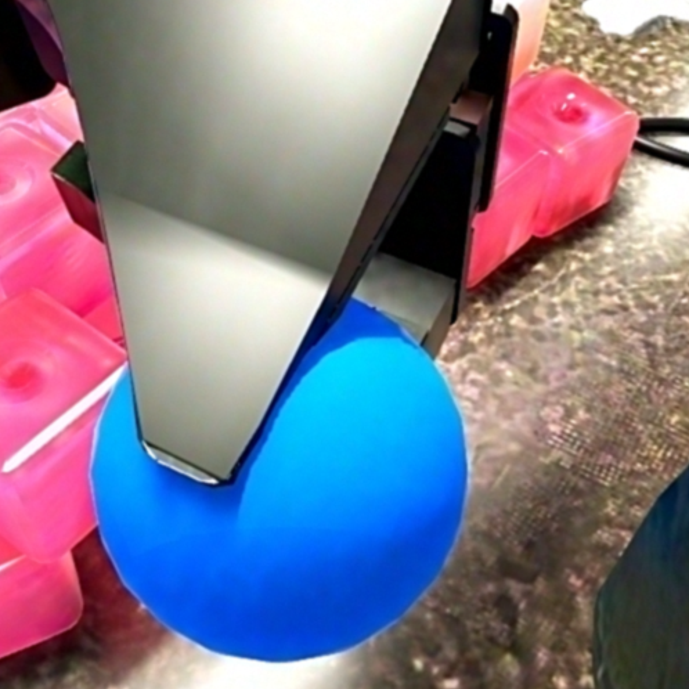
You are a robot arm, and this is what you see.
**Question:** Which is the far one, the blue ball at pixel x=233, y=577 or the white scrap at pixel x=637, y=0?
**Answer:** Farther: the white scrap

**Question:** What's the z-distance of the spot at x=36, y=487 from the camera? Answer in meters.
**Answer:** It's 0.234 meters away.

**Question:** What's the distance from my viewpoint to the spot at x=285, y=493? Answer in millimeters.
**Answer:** Looks like 105 millimeters.

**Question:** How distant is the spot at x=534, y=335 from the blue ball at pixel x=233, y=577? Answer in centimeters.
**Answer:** Roughly 31.6 centimeters.

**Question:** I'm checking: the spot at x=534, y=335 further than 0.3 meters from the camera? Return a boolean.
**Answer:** True

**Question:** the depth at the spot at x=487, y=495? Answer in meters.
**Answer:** It's 0.349 meters away.

